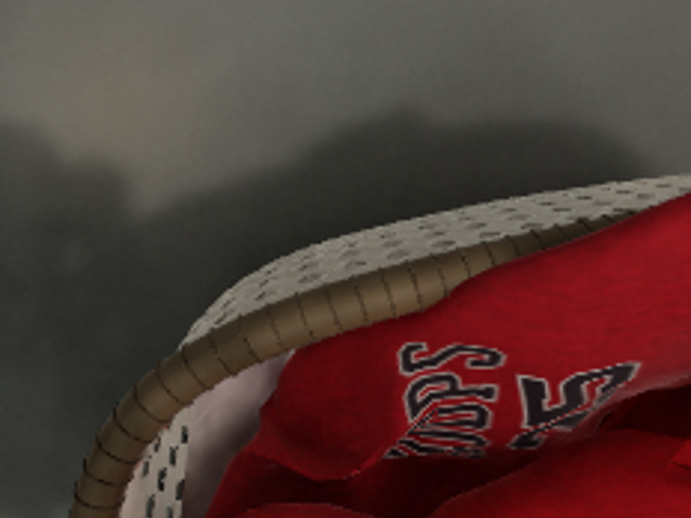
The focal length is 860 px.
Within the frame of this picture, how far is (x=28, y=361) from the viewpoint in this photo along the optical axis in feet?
1.047

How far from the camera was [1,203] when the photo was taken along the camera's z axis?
0.306 metres

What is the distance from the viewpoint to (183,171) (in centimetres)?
32.5

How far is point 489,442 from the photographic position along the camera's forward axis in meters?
0.208

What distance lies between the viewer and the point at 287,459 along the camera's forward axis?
0.210m

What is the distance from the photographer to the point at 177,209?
0.327 meters

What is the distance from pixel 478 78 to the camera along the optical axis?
358 millimetres

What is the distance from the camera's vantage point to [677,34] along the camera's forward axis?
386mm
